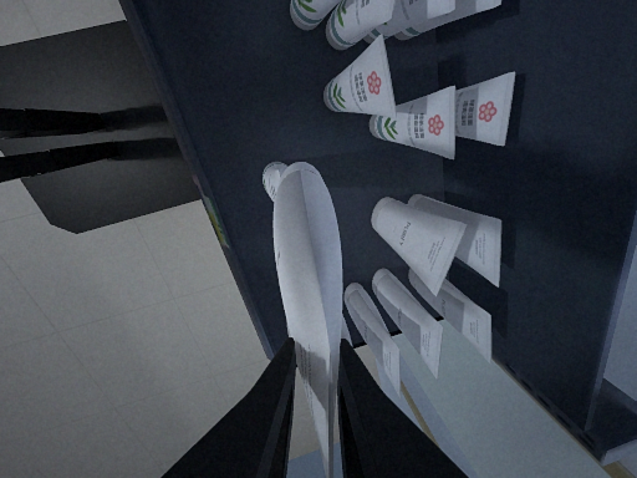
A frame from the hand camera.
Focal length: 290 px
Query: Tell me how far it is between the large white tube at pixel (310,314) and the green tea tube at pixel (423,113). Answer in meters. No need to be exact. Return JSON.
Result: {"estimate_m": 0.26}
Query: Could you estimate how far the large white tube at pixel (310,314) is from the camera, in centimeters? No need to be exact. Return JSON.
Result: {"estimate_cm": 7}
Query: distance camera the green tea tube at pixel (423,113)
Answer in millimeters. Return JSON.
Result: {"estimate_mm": 268}
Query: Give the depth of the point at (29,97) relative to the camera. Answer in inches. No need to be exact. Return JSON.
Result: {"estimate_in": 37}
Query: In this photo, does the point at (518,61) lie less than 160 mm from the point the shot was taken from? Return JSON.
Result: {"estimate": false}
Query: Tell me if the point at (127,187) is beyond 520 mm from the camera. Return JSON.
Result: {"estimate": true}
